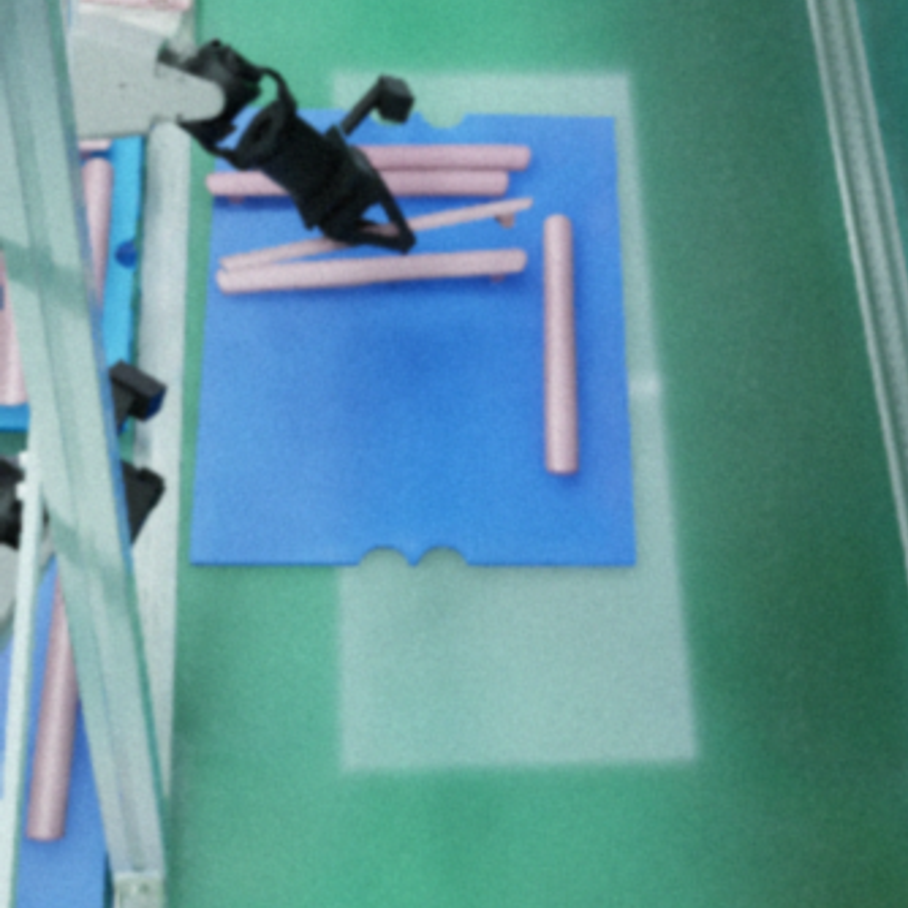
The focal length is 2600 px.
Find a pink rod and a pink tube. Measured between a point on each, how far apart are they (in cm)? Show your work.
Pink rod: pixel (259, 275), depth ~ 228.6 cm
Pink tube: pixel (449, 159), depth ~ 239.0 cm
Difference in the image plane ~ 19.1 cm
Depth difference = 239.0 - 228.6 = 10.4 cm
Total distance = sqrt(difference in the image plane**2 + depth difference**2) = sqrt(19.1**2 + 10.4**2) = 21.7 cm
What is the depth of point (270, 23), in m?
2.493
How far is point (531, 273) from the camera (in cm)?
233.8
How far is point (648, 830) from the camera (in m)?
2.026
